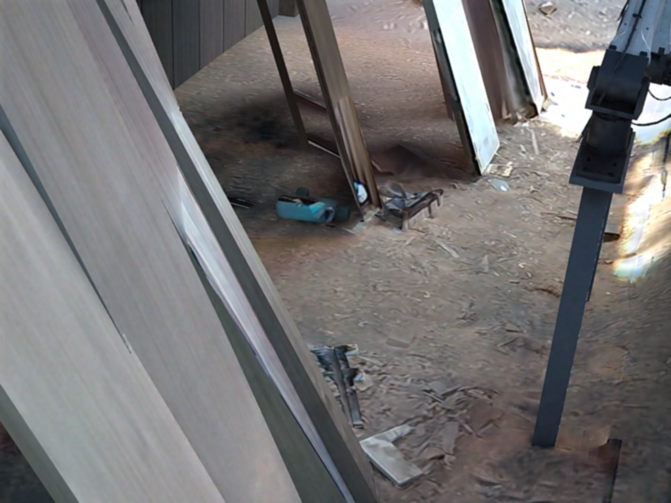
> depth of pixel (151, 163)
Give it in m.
1.43
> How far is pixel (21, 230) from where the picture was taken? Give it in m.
0.97
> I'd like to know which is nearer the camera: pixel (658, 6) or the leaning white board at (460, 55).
pixel (658, 6)
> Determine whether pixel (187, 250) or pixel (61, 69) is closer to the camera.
pixel (61, 69)
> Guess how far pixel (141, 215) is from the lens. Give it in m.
1.13
